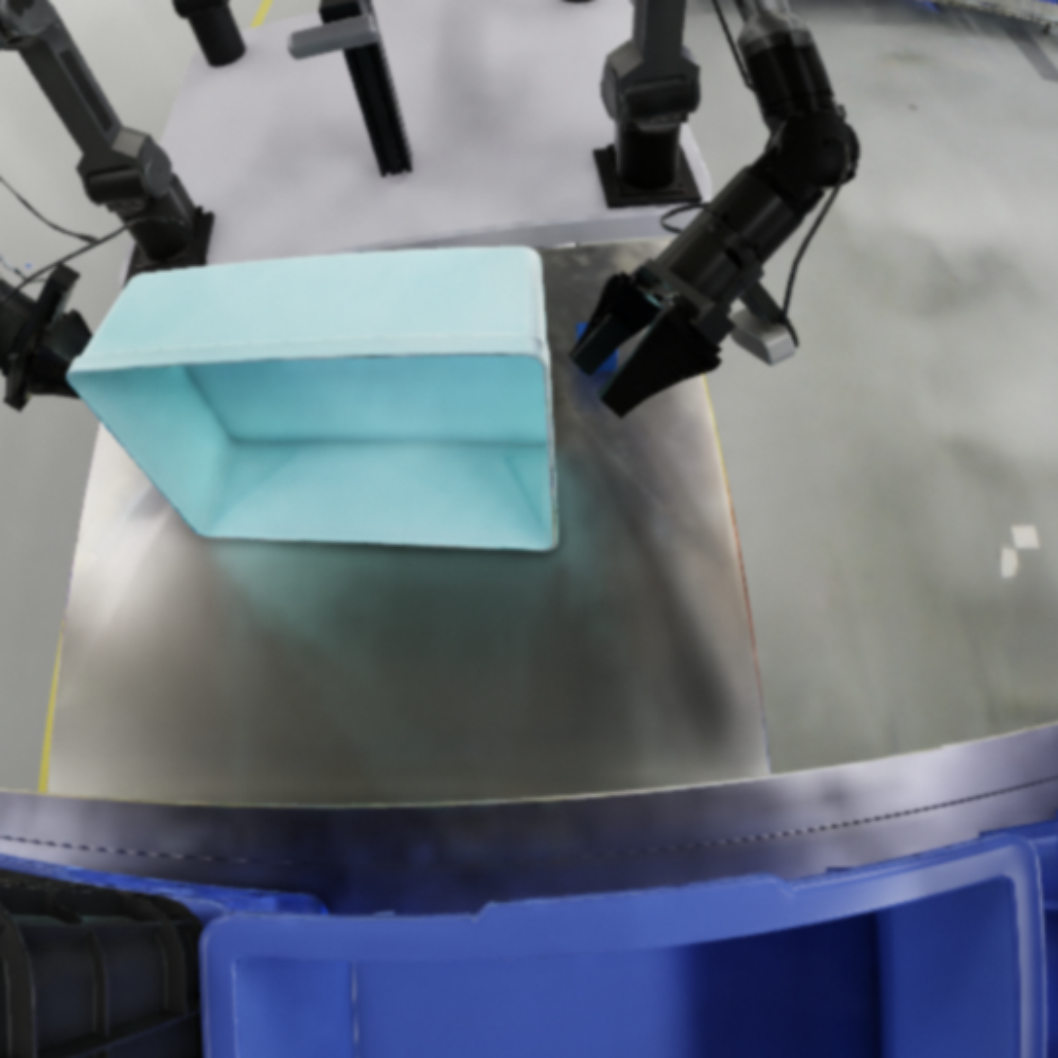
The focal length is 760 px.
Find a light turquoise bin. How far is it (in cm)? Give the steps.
Location: (279, 399)
Endpoints: (95, 415), (552, 396)
Apparent size = sqrt((552 - 95)**2 + (415 - 396)**2) = 457 px
True size ~ 35.8 cm
Distance = focal length * true size / apparent size = 760 * 35.8 / 457 = 59.5 cm
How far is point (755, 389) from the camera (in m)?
1.54
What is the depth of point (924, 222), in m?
1.65
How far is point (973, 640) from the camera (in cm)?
125.4
